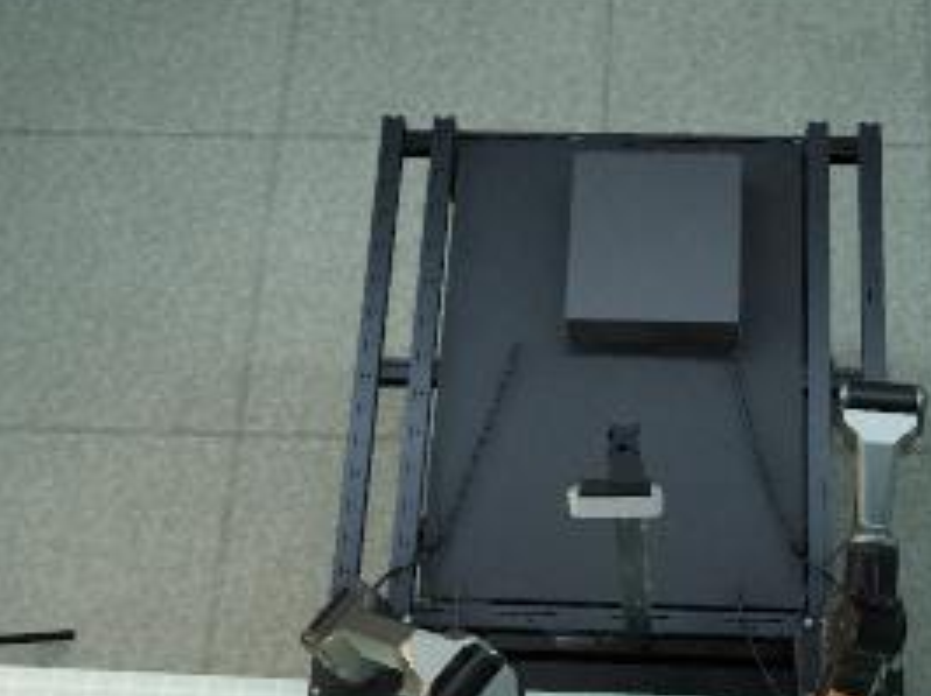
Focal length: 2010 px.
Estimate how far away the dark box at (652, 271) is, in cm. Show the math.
Actual size: about 27.1 cm
Edge pixels: (652, 151), (652, 342)
Apparent size = 342 - 151 = 191 px
Distance = focal length * actual size / apparent size = 2010 * 27.1 / 191 = 285.2 cm
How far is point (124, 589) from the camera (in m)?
3.322
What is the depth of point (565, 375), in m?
2.662
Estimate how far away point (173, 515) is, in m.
3.378
